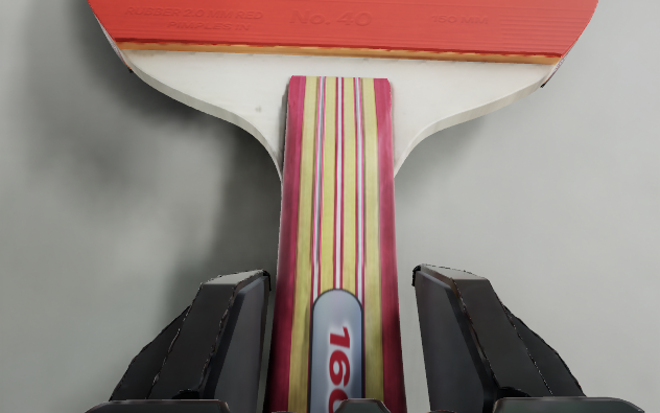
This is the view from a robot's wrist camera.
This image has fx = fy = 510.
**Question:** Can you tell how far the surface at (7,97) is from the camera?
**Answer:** approximately 6.1 in

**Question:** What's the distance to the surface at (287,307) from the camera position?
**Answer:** approximately 3.7 in

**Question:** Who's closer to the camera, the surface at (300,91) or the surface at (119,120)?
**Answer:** the surface at (300,91)

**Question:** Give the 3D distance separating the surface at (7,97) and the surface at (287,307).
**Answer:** approximately 4.7 in

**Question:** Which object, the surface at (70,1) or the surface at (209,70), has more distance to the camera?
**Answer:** the surface at (70,1)

